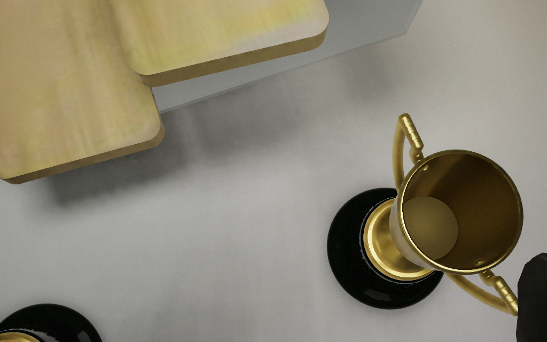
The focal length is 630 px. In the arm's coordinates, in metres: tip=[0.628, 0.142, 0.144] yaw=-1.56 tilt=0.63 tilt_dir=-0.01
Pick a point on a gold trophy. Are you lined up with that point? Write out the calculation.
Gold trophy: at (388, 244)
Going straight down, the gripper lands at: (248, 308)
Offset right in the picture ≈ 0.047 m
Offset up in the picture ≈ 0.020 m
Picture right, in the arm's axes = (cos(yaw), sin(yaw)) = (cos(-1.56), sin(-1.56)) = (0.011, -1.000)
Picture up, in the arm's axes = (-sin(yaw), cos(yaw)) = (1.000, 0.011)
Move = offset right * picture right + offset up * picture up = 0.047 * (0.011, -1.000) + 0.020 * (1.000, 0.011) = (0.021, -0.047) m
Target = tip + move = (0.628, 0.142) + (0.021, -0.047) = (0.649, 0.095) m
Length of the move = sqrt(0.021^2 + (-0.047)^2) = 0.051 m
Lined up (within 0.02 m)? 0.051 >= 0.02, so no
